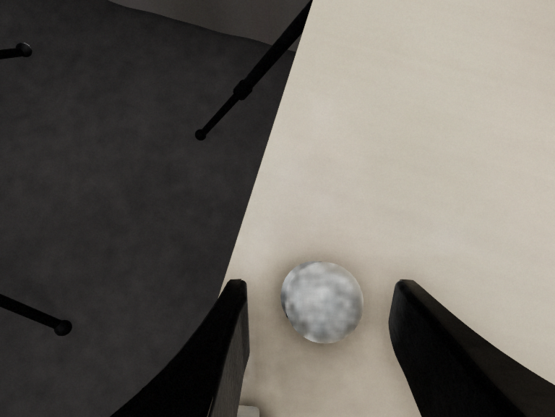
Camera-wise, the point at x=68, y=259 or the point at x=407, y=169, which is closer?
The point at x=407, y=169.

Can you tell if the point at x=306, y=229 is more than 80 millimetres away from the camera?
Yes.

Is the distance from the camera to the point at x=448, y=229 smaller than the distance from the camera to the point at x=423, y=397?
No.

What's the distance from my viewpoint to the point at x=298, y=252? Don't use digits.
One hundred forty-two millimetres.

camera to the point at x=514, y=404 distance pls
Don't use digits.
Sixty-two millimetres.

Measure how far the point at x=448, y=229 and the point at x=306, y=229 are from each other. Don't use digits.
Sixty-one millimetres.

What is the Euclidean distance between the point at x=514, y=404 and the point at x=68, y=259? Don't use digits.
One thousand two millimetres.

